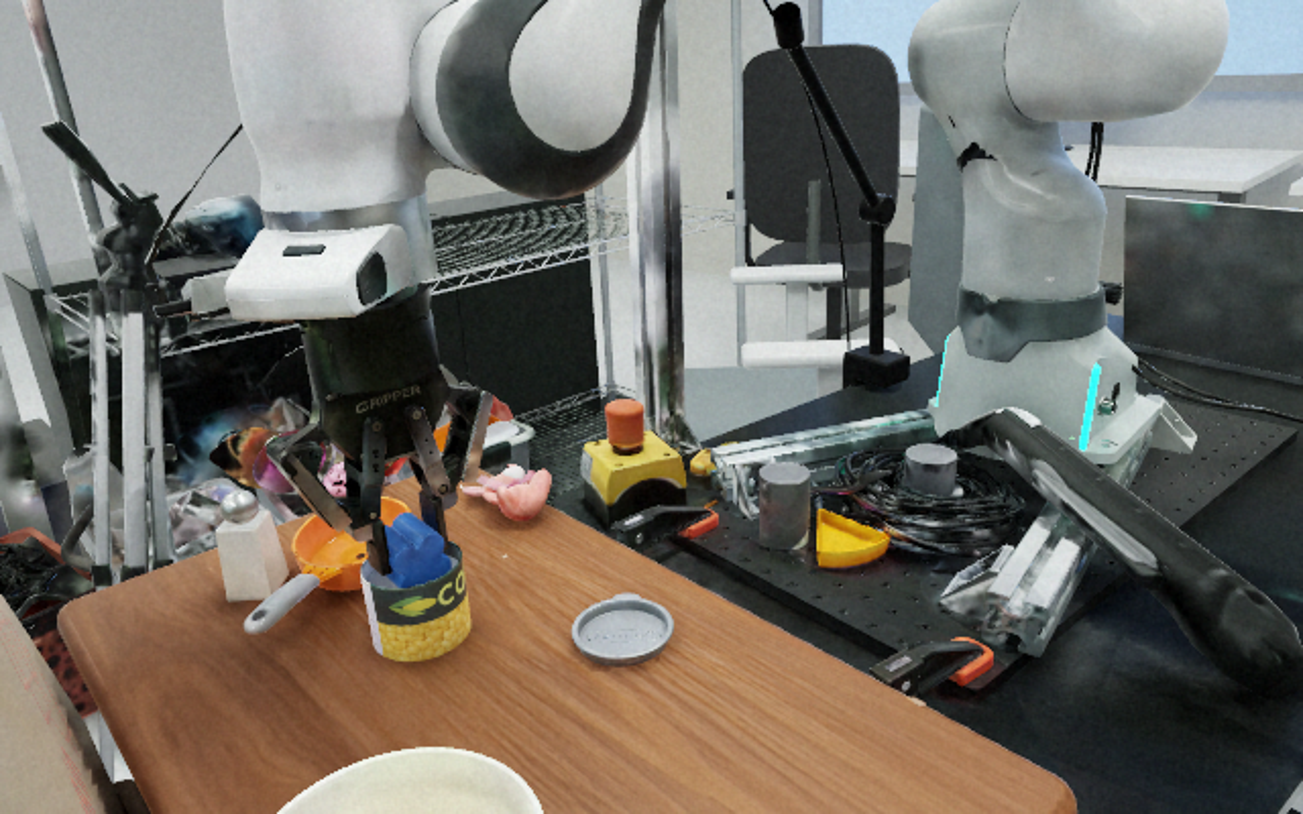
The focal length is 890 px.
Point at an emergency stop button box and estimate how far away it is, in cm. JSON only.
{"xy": [632, 471], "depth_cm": 81.1}
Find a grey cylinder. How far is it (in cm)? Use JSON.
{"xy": [774, 509], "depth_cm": 73.5}
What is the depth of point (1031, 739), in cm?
54.6
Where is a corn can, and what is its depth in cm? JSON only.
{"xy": [408, 635], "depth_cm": 56.6}
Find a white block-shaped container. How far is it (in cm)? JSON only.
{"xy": [243, 540], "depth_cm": 63.6}
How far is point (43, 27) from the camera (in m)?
1.257
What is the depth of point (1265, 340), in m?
1.079
